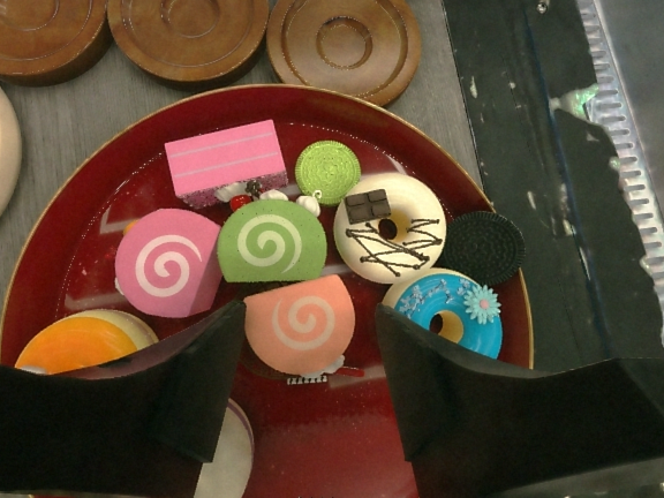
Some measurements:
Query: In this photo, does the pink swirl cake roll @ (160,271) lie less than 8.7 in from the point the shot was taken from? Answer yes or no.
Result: yes
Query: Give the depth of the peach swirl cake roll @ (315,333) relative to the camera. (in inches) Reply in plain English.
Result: That's 5.6 in.
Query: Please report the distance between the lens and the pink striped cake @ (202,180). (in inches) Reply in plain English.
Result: The pink striped cake @ (202,180) sits about 5.9 in away.
